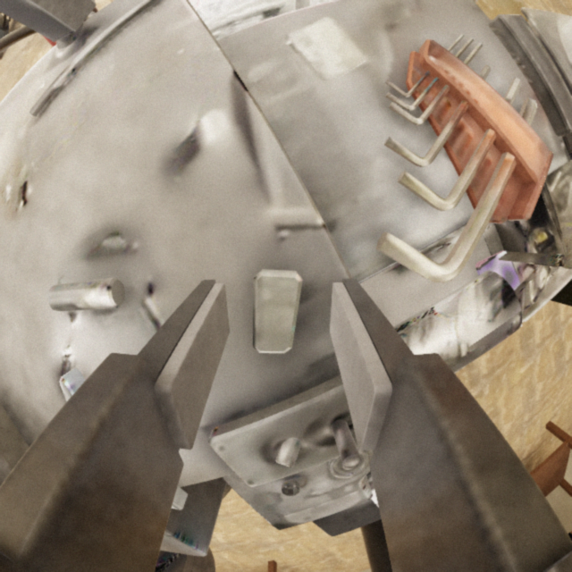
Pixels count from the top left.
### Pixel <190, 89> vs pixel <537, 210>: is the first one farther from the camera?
No

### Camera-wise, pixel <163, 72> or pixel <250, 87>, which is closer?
Pixel <163, 72>

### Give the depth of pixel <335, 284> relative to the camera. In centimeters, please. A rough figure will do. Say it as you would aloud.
Eight centimetres

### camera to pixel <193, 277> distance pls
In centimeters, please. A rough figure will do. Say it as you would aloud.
Eleven centimetres

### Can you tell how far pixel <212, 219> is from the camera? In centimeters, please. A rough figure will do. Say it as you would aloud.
Ten centimetres

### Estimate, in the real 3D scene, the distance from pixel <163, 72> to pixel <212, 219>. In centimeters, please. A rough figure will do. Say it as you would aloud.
Seven centimetres

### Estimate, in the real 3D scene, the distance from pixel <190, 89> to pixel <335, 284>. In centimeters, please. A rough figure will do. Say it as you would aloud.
Ten centimetres

